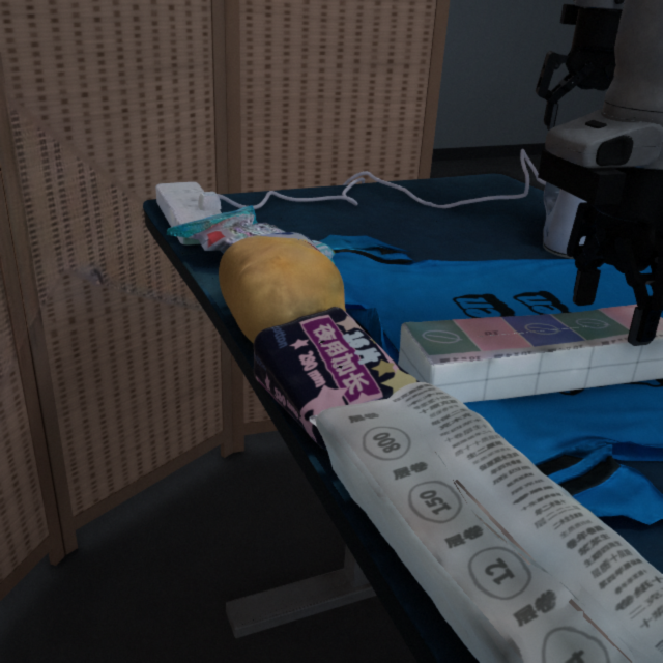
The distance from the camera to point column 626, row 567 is 0.37 metres.
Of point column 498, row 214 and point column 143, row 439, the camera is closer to point column 498, row 214.
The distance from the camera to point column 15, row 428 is 1.30 metres.
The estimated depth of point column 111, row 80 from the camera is 1.24 metres.
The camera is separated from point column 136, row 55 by 1.27 metres.
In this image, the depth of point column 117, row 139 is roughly 1.29 metres.
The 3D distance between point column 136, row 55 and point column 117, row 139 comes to 0.15 metres.
